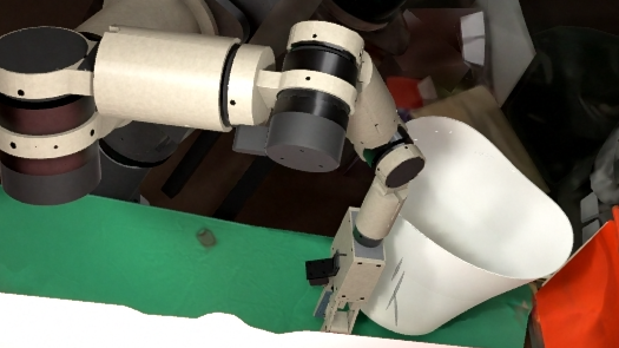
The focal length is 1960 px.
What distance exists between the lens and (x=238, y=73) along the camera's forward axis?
1974 mm

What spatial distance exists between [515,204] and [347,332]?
36.3 cm

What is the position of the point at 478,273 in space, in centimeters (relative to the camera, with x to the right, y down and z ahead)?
(20.8, 12.2, 240.9)

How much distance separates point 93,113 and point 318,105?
0.28 metres

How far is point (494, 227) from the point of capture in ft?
8.65

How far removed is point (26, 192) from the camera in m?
2.10

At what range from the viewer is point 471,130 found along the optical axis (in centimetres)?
260.4

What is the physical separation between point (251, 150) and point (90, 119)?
0.660 ft

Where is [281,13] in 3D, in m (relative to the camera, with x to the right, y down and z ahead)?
(-0.034, -0.191, 2.331)

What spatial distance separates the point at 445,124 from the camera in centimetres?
258.9

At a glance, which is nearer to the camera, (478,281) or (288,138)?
(288,138)

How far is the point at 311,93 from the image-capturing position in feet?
6.43

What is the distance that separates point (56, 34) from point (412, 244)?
22.60 inches

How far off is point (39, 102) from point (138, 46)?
0.427 ft

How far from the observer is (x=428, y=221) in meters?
2.67

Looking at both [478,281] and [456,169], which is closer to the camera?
[478,281]

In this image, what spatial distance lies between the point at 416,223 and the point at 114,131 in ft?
1.44

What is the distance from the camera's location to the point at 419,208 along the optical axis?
266.3 centimetres

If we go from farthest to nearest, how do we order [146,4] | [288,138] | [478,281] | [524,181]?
[524,181] > [478,281] > [146,4] > [288,138]

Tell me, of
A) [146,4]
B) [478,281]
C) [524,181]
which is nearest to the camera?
[146,4]

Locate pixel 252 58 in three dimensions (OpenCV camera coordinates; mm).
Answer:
(-57, -117, 1981)

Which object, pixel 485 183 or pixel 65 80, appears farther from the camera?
pixel 485 183

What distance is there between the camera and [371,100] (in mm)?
2087
